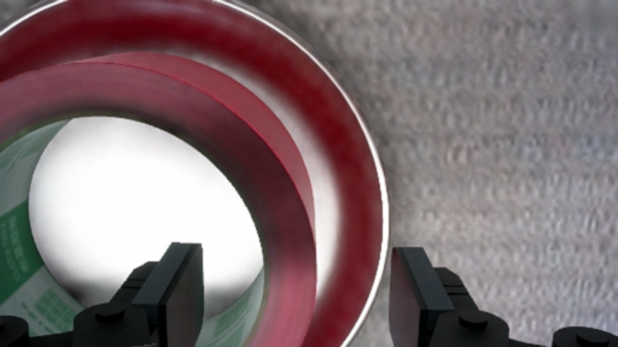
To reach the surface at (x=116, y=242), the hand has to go left.
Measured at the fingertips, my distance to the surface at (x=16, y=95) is 0.08 m.
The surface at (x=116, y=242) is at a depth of 0.20 m.
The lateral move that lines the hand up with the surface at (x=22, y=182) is 0.08 m left.
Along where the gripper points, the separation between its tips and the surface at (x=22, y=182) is 0.04 m.
